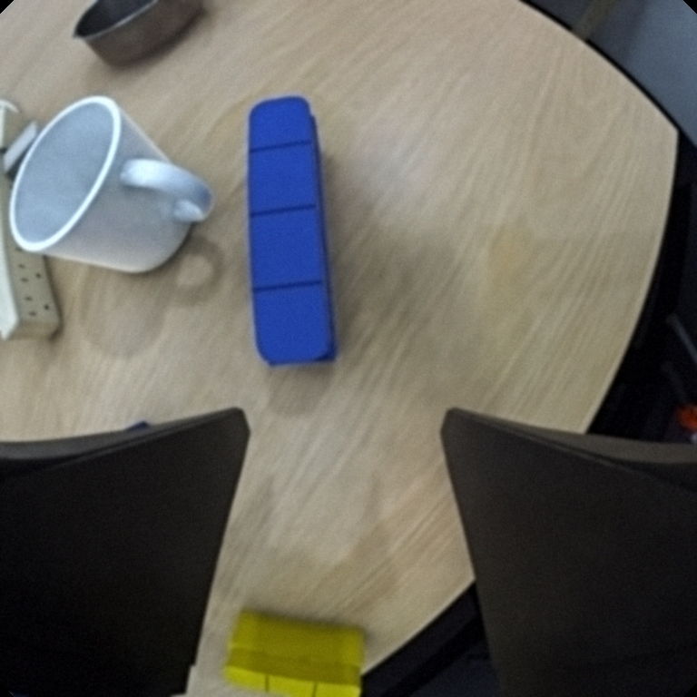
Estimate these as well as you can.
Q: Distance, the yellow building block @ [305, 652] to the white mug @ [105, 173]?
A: ~294 millimeters
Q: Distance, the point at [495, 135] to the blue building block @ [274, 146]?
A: ~153 millimeters
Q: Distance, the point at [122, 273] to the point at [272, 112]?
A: ~143 millimeters
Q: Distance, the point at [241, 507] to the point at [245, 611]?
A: ~101 millimeters
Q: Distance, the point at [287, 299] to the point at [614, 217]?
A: ~243 millimeters
